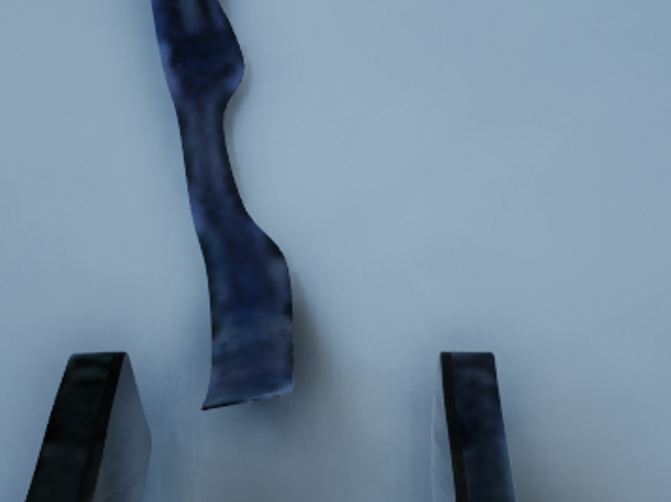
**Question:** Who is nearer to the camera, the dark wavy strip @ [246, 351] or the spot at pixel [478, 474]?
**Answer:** the spot at pixel [478, 474]

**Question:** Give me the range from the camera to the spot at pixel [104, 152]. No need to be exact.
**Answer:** 15 cm

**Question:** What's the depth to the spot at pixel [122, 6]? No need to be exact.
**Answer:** 16 cm

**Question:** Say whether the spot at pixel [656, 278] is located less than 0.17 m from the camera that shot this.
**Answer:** yep

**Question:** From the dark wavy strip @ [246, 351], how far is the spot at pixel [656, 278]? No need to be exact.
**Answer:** 7 cm

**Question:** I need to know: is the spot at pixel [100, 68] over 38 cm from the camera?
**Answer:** nope

